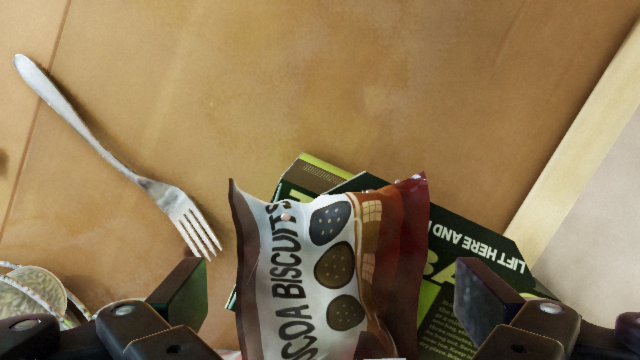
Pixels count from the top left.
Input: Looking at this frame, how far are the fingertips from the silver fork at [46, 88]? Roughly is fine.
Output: 9 inches
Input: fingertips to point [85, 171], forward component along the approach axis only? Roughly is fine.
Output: 5 inches
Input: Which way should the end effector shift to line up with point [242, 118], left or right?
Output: Left
